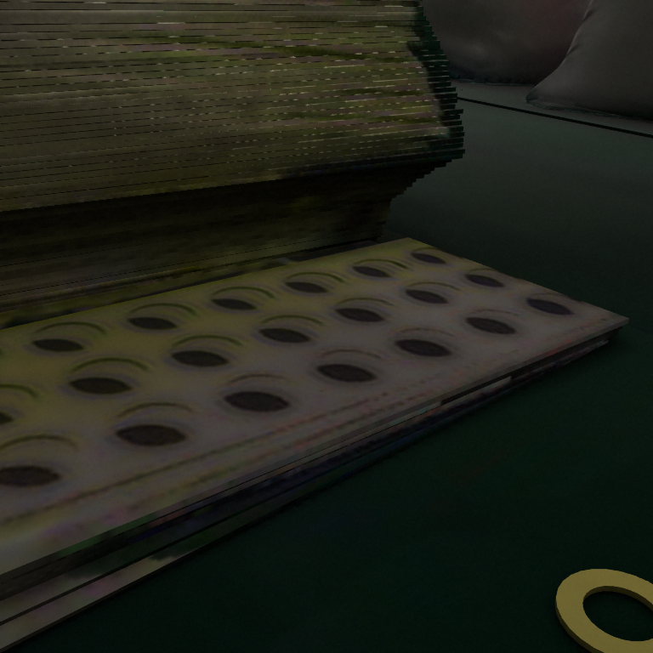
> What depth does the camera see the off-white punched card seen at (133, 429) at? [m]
Approximately 0.186 m.
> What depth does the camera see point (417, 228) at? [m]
Approximately 0.384 m.
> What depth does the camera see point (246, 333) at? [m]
Approximately 0.237 m.
